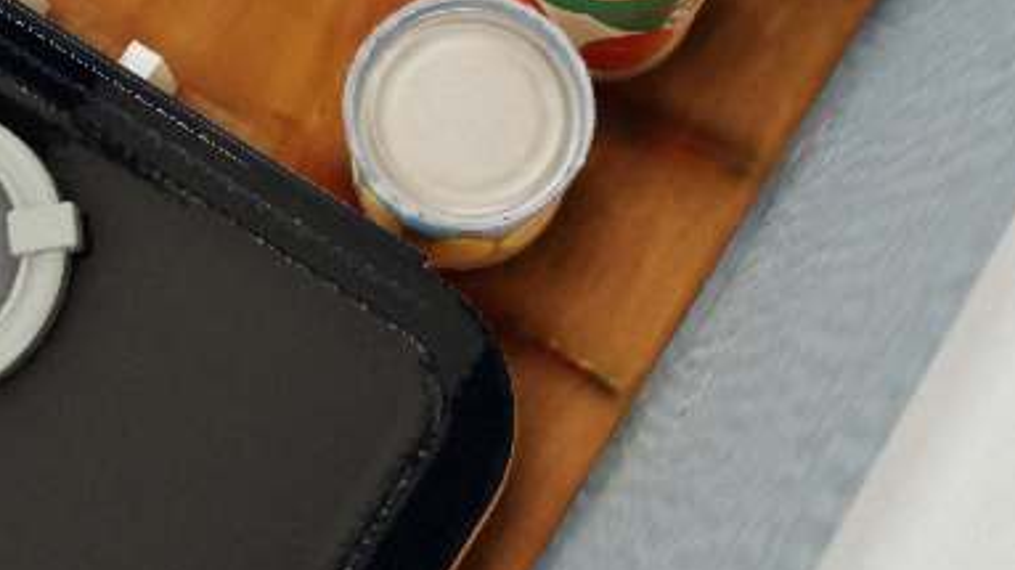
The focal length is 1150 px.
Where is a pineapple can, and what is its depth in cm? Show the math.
Position in the image: (470, 120)
Edge pixels: (358, 54), (564, 191)
Span in pixels = √((564 − 358)² + (191 − 54)²) = 247 px
Actual span ≈ 6.9 cm
Distance from the camera = focal length × actual span / span in pixels = 1150 × 6.9 / 247 = 32.1 cm
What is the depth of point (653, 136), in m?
0.373
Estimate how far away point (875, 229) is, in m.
0.210
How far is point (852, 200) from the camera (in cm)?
24.3
